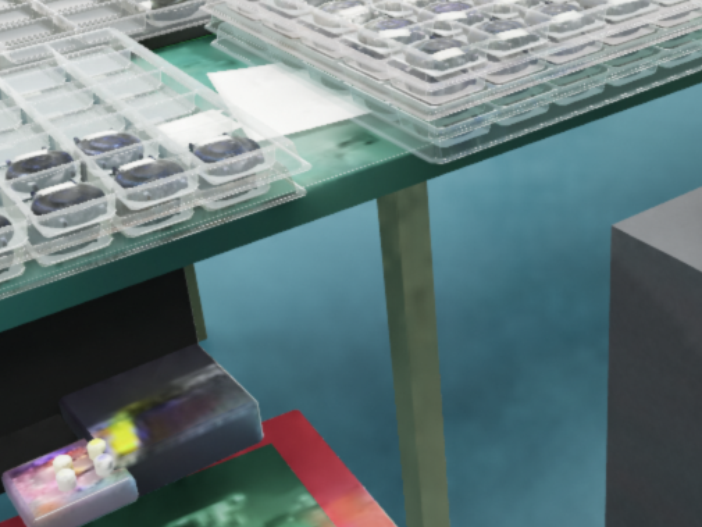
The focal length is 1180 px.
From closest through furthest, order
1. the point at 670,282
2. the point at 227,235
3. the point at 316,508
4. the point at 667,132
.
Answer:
1. the point at 670,282
2. the point at 227,235
3. the point at 316,508
4. the point at 667,132

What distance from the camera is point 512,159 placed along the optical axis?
2514 millimetres

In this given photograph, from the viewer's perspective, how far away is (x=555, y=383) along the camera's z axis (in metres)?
1.803

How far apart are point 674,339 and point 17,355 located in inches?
15.51

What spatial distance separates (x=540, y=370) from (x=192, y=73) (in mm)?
1025

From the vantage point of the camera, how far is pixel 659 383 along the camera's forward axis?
69.1cm

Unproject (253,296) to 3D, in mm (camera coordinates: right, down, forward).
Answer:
(-173, 60, 2115)

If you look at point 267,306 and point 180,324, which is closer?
point 180,324

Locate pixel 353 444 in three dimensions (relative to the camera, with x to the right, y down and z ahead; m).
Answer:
(0.005, 0.264, 1.722)

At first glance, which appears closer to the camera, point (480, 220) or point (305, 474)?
point (305, 474)

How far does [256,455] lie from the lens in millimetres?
864

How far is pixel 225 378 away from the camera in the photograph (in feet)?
2.486

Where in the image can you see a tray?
(20,22)

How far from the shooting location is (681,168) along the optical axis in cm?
240.1

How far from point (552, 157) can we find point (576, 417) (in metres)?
0.907

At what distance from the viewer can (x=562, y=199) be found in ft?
7.648

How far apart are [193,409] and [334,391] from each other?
1.116 meters

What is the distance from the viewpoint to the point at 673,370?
0.676m
